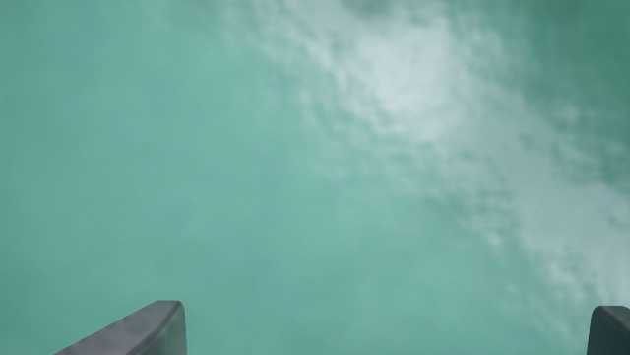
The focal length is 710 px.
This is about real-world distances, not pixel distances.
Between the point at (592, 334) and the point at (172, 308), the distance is 0.062 m.
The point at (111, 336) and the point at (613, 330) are 0.067 m apart.
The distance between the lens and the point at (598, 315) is 0.104 m.
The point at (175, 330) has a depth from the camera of 0.101 m.
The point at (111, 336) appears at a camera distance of 0.089 m.
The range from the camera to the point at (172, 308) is 0.102 m.
